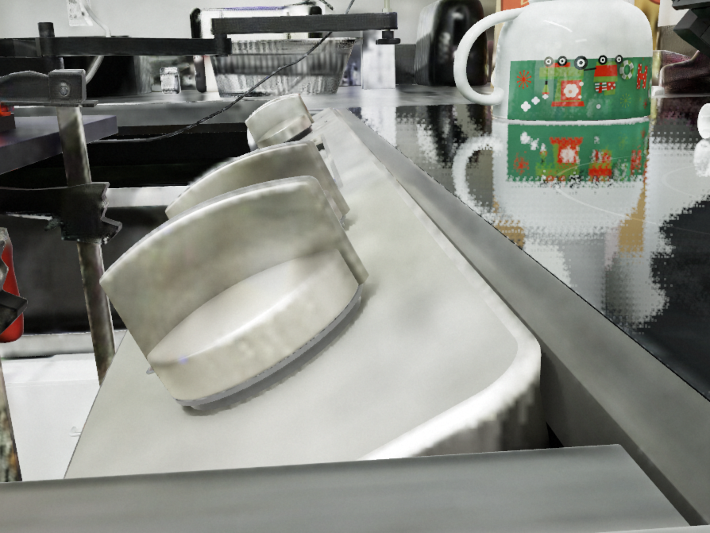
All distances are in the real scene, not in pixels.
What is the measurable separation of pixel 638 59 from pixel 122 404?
479 millimetres

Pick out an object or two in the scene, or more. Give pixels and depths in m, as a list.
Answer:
- white green cup (546,75): 0.552 m
- stove knob (267,133): 0.645 m

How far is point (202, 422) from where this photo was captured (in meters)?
0.16

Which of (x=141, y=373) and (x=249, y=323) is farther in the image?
(x=141, y=373)

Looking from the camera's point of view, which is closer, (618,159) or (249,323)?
(249,323)

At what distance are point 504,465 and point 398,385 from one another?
39 mm

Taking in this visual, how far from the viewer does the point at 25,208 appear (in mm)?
599

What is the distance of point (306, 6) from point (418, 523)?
1707mm

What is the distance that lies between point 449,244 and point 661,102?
0.69m

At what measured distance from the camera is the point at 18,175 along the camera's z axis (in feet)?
5.35

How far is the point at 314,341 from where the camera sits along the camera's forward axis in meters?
0.15

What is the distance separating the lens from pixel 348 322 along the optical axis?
16.4cm

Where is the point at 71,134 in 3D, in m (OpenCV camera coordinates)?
(-0.219, -0.102, 0.585)

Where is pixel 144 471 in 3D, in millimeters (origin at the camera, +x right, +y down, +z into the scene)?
(-42, 41, 150)

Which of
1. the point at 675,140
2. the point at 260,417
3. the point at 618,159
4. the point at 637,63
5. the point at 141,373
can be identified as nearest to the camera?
the point at 260,417

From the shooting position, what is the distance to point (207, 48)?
1.00 metres

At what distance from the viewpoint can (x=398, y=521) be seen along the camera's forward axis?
76mm

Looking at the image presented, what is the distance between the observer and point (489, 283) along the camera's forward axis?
0.16 meters
